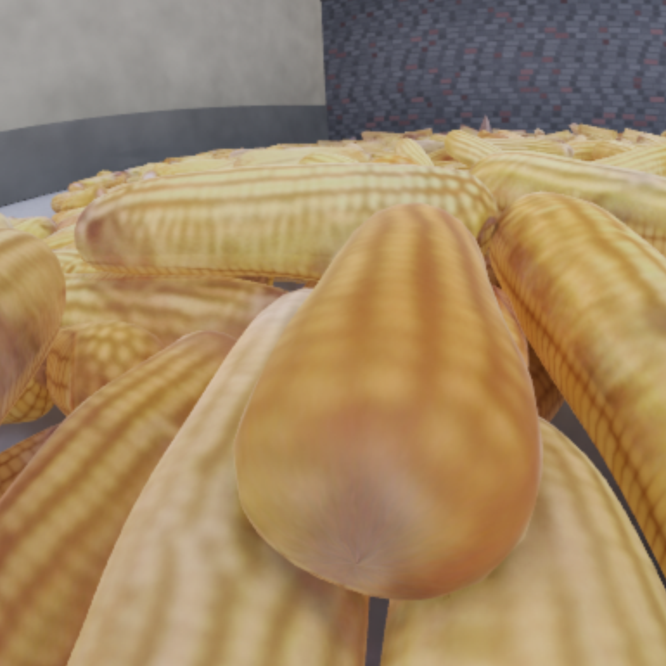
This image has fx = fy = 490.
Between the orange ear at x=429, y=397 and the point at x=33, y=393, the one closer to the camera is the orange ear at x=429, y=397.
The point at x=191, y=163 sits 70 cm from the camera.
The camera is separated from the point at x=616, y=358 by 9 cm.
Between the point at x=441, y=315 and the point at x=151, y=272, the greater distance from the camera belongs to the point at x=151, y=272.
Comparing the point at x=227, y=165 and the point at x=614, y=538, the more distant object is the point at x=227, y=165.
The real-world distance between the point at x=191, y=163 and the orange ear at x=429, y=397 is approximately 74 cm.
